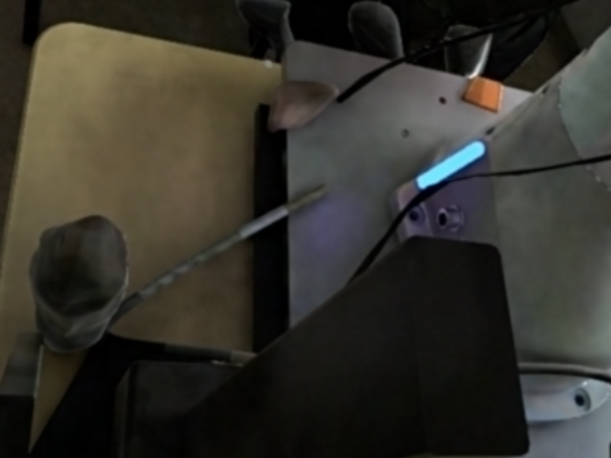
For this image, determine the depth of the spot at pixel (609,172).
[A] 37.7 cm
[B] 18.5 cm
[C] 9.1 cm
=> A
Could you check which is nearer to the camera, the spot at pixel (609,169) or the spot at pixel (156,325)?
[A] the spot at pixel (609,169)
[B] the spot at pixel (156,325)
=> A
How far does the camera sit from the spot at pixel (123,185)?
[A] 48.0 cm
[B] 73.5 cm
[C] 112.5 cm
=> A
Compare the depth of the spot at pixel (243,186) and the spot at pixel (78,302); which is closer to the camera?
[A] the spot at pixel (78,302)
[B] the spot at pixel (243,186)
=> A
